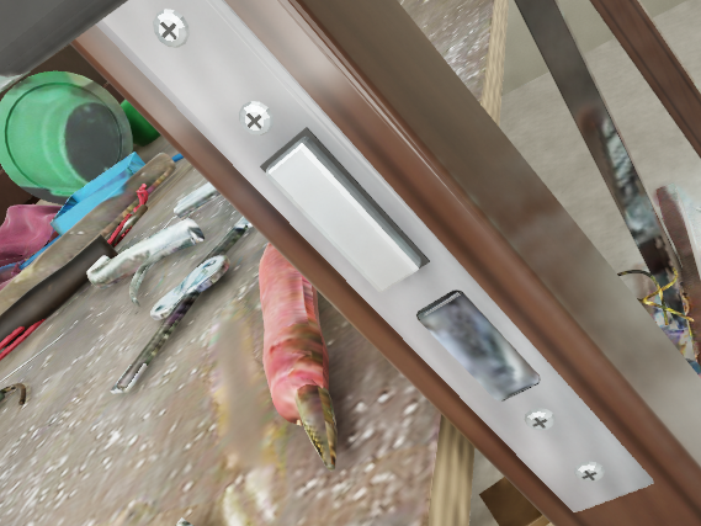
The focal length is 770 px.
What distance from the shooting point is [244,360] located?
27.6 centimetres

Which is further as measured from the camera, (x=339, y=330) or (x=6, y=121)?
(x=6, y=121)

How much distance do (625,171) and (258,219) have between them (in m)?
1.193

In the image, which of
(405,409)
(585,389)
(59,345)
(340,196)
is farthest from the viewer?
(59,345)

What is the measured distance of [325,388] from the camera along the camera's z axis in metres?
0.209

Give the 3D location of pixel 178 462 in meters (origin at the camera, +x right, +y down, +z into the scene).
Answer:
(-0.055, 0.064, 0.242)

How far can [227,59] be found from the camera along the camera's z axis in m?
0.141

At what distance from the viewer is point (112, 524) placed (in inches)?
9.22

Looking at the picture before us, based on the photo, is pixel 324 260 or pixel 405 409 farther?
pixel 405 409

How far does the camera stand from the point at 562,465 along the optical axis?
18.1cm

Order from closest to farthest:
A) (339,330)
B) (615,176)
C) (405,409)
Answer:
(405,409) < (339,330) < (615,176)

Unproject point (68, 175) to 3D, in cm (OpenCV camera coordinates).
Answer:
(-26.5, -8.2, 72.9)

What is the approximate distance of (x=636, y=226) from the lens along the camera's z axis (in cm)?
130.0

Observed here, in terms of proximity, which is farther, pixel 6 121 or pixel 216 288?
pixel 6 121

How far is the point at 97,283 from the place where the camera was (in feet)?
1.540

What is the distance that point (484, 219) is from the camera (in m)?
0.152

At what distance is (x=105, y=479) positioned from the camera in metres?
0.262

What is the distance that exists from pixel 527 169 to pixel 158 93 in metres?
0.092

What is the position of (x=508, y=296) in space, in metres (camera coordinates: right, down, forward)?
(0.032, 0.007, 0.159)

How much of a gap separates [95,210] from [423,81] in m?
0.485

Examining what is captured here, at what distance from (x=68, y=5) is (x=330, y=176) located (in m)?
0.109

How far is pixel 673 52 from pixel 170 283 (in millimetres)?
753

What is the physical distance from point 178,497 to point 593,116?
111.7cm
